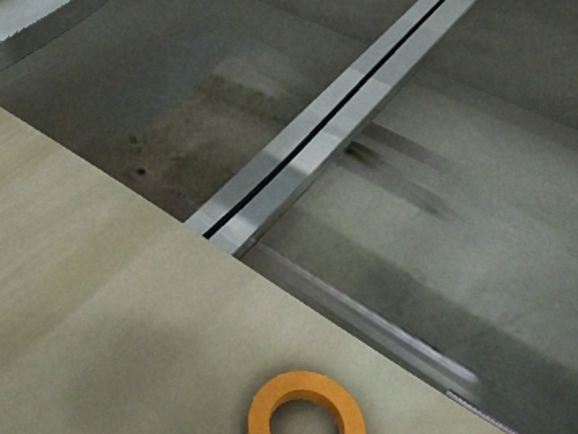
Where along the depth axis is the orange circle at column 335, row 402, counting from the camera?
~201 mm.
The surface at column 125, row 41 or the surface at column 406, row 282, which one's closer?
The surface at column 406, row 282.
the depth at the surface at column 90, row 324?
~219 mm.
Looking at this photo, what's the depth of the surface at column 538, row 387?
~1058 mm.
What is the Euclidean distance between the orange circle at column 335, row 402 and the surface at column 125, row 41?
~1737 mm.
camera-to-surface at column 497, row 73 minus camera-to-surface at column 25, row 195?
~1500 mm.
